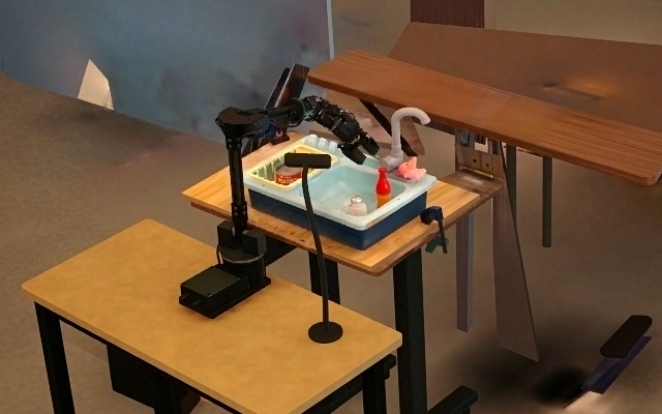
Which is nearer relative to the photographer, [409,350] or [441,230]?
[441,230]

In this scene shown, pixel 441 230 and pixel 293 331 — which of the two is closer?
pixel 293 331

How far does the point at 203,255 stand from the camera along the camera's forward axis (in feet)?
11.847

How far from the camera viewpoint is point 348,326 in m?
3.322

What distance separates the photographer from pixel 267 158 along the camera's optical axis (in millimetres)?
3758

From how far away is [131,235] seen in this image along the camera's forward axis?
3709mm

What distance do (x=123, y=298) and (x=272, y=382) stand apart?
18.75 inches

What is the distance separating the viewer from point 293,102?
3486 millimetres

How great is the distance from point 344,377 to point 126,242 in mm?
754

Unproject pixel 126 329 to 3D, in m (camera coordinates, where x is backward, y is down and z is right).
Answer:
(-3.362, 0.257, -0.428)

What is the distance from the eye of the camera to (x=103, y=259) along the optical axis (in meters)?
3.622

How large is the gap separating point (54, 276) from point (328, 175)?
662mm

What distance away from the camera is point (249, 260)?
3.414m

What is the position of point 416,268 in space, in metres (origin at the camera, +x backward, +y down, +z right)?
(-3.752, 0.144, 0.200)

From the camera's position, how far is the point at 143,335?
3338 millimetres

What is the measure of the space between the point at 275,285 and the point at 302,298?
8.4cm
